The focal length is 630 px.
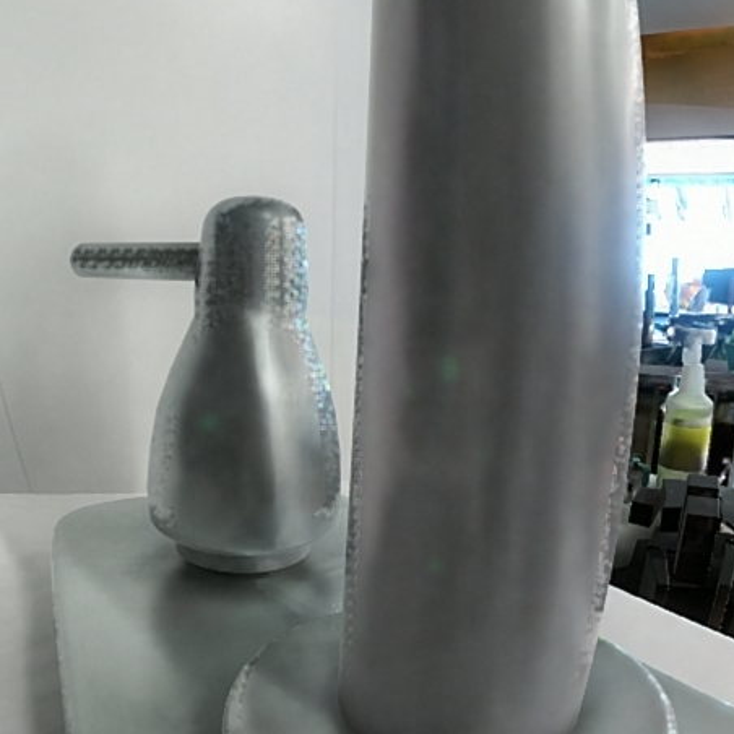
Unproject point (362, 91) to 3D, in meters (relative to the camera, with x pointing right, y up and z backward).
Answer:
(-0.001, 0.078, -0.167)

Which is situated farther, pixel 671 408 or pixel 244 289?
pixel 671 408

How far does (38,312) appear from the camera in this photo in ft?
0.440

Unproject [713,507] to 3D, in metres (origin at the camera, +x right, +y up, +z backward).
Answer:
(0.317, -0.136, -0.513)

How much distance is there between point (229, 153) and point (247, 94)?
0.017 metres

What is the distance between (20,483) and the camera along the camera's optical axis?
13.7cm

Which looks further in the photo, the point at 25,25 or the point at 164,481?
the point at 25,25

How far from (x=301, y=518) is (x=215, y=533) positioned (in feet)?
0.036

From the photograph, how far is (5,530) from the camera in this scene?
0.115 meters

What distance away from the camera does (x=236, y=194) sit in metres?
0.154

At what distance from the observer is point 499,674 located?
0.035 m

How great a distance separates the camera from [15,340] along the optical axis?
0.435 feet

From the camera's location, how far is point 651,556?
53.1cm

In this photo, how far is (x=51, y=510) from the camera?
130 mm

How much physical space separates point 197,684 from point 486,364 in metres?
0.046

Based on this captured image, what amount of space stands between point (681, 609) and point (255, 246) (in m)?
0.571

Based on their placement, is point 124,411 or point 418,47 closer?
point 418,47

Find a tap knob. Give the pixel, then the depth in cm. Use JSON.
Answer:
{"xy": [273, 424], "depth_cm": 7.6}

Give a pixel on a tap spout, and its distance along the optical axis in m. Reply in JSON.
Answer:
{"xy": [512, 419], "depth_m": 0.033}

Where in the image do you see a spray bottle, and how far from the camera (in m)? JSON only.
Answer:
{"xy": [679, 463], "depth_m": 0.947}
